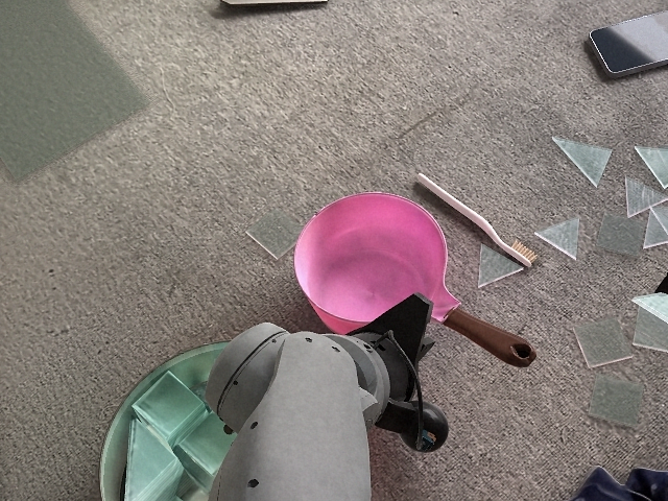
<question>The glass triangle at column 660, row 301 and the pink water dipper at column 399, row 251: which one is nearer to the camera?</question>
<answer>the glass triangle</answer>
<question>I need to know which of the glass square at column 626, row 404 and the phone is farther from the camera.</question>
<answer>the phone</answer>
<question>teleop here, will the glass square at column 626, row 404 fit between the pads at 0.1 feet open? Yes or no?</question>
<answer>no</answer>
